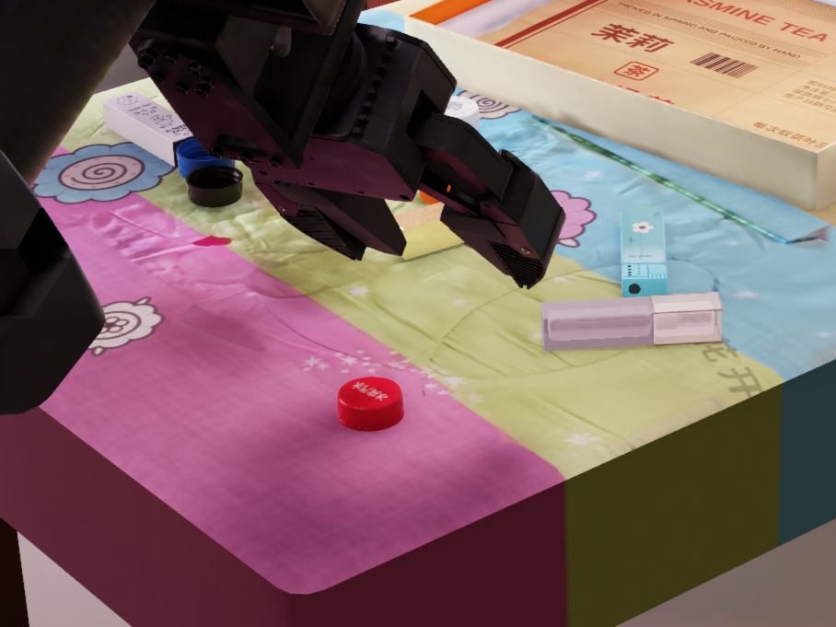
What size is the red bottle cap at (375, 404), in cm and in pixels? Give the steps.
Real span ≈ 3.0 cm
Opposite edges: (336, 404), (403, 404)
Span in pixels = 403 - 336 = 67 px
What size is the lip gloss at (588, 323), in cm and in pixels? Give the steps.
Real span ≈ 5.4 cm
Opposite edges: (541, 326), (653, 320)
Span in pixels = √((653 - 541)² + (326 - 320)²) = 112 px
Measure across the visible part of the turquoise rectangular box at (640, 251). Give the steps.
Real span ≈ 2.3 cm
Opposite edges: (620, 252), (665, 251)
Span in pixels = √((665 - 620)² + (252 - 251)²) = 45 px
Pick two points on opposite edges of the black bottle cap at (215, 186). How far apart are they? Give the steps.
Real span ≈ 3.0 cm
Opposite edges: (187, 186), (242, 186)
Span in pixels = 242 - 187 = 55 px
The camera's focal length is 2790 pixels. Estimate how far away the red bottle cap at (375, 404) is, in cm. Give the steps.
Depth = focal length · real span / span in pixels = 2790 · 3.0 / 67 = 124.9 cm
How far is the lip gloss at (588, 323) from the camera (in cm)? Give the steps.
Depth = focal length · real span / span in pixels = 2790 · 5.4 / 112 = 134.5 cm
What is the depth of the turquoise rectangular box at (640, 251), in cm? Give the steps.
Depth = focal length · real span / span in pixels = 2790 · 2.3 / 45 = 142.6 cm
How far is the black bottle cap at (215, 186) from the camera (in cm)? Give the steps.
Depth = focal length · real span / span in pixels = 2790 · 3.0 / 55 = 152.2 cm
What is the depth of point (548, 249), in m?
1.18
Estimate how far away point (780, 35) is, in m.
1.67
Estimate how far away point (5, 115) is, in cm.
84.8
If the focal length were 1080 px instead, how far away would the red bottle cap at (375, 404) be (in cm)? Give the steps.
Depth = focal length · real span / span in pixels = 1080 · 3.0 / 67 = 48.4 cm
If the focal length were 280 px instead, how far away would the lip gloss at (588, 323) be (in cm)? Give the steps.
Depth = focal length · real span / span in pixels = 280 · 5.4 / 112 = 13.5 cm
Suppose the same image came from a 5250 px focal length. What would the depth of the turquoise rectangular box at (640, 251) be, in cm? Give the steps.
Depth = focal length · real span / span in pixels = 5250 · 2.3 / 45 = 268.3 cm
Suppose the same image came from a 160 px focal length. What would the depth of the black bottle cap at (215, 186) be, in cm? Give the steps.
Depth = focal length · real span / span in pixels = 160 · 3.0 / 55 = 8.7 cm
